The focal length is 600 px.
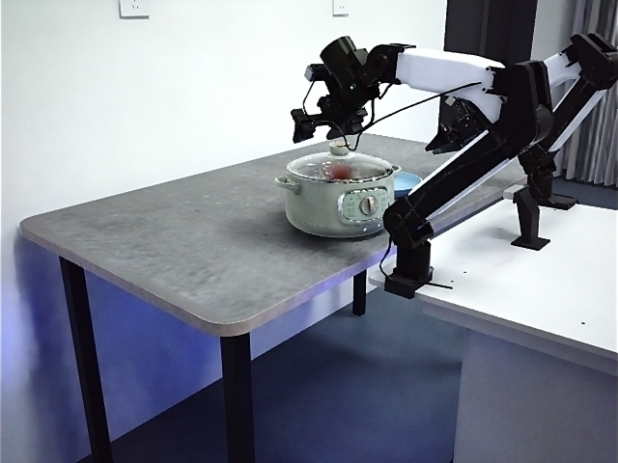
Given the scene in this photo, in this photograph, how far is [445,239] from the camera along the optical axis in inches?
50.77

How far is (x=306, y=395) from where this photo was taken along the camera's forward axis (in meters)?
2.02

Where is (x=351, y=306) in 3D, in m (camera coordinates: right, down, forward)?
(0.183, 0.326, 2.611)

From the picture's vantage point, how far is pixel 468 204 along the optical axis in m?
1.53

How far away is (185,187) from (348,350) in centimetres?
96.6

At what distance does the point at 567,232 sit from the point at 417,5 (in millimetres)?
1532

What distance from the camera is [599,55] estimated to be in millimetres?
1275

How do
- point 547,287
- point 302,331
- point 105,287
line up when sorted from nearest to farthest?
1. point 547,287
2. point 105,287
3. point 302,331

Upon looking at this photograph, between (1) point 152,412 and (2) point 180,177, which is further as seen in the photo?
(1) point 152,412

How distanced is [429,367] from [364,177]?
1.15 metres

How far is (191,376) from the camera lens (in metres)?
2.00

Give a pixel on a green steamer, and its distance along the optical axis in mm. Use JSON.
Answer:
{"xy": [346, 202], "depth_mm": 1239}

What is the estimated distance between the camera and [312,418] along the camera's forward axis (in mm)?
1908

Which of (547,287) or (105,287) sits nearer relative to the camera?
(547,287)

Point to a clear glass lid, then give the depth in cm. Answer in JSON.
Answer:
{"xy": [365, 168], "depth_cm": 127.7}

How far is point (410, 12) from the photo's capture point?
247.7 centimetres

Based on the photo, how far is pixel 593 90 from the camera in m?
1.32

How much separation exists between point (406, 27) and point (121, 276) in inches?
70.82

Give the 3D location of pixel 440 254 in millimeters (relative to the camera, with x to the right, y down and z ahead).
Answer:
(267, 46, 1214)
